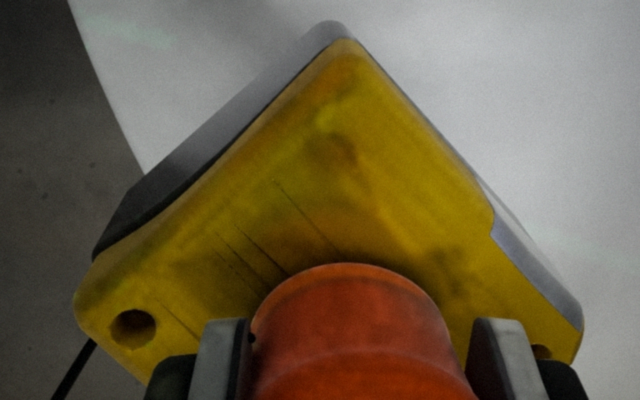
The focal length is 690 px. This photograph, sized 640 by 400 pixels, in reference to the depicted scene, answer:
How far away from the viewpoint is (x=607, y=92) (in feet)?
0.846

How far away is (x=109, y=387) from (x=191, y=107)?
3.108ft

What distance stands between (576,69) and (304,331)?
0.195 metres

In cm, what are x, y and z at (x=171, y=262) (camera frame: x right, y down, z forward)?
(-2.6, 1.1, 12.3)

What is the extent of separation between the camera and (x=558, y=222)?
0.273m

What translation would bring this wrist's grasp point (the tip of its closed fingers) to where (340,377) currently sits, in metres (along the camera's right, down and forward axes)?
(-0.004, -0.003, -0.027)

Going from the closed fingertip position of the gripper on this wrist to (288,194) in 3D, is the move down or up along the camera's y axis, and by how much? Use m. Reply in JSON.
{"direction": "up", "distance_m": 0.026}

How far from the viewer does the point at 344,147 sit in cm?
11.7

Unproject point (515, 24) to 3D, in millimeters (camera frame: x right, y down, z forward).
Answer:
(71, -64, 251)

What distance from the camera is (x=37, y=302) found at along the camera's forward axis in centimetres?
105.7

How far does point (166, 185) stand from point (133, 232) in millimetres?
12

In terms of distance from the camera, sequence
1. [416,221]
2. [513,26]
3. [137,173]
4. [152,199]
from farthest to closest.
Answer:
[137,173], [513,26], [152,199], [416,221]

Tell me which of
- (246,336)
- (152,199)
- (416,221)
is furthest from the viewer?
(152,199)

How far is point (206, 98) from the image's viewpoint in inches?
10.22

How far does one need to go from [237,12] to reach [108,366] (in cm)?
95.0

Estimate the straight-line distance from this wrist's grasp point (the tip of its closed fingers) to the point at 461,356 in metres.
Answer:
0.028

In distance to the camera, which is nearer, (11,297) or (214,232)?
(214,232)

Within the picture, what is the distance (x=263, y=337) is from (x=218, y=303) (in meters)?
0.019

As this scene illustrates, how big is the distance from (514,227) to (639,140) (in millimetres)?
146

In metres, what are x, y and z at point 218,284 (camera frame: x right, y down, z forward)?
(-0.018, 0.015, 0.124)

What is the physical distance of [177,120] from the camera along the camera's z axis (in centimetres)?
26.2

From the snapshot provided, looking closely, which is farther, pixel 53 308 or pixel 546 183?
pixel 53 308

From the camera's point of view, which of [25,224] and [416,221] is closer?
[416,221]

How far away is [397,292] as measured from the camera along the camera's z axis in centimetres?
11.0

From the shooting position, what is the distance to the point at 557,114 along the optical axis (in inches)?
10.25

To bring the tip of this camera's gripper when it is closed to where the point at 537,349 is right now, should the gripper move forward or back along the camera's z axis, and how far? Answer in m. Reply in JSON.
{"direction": "forward", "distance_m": 0.027}

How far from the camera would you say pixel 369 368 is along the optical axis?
0.281 feet
